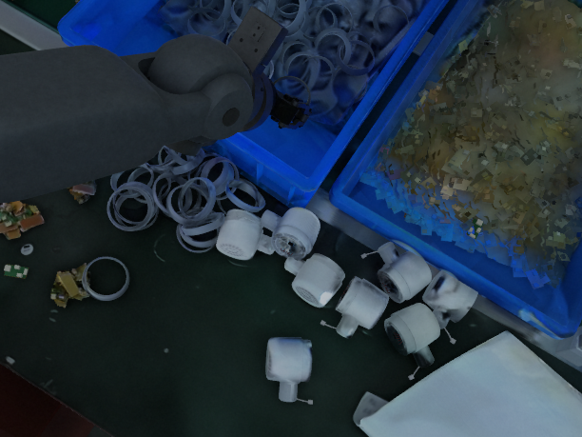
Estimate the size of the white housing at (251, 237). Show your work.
Actual span ≈ 7.5 cm
Edge pixels: (219, 228), (270, 243)
Apparent span = √((270 − 219)² + (243 − 228)²) = 53 px
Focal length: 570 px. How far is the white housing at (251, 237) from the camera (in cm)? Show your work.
Depth = focal length × actual span / apparent span = 570 × 7.5 / 53 = 80.7 cm
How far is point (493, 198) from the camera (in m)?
0.840
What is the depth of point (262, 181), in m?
0.828
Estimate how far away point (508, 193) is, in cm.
85.0
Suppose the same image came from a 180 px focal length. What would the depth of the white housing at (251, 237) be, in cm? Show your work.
Depth = focal length × actual span / apparent span = 180 × 7.5 / 53 = 25.5 cm
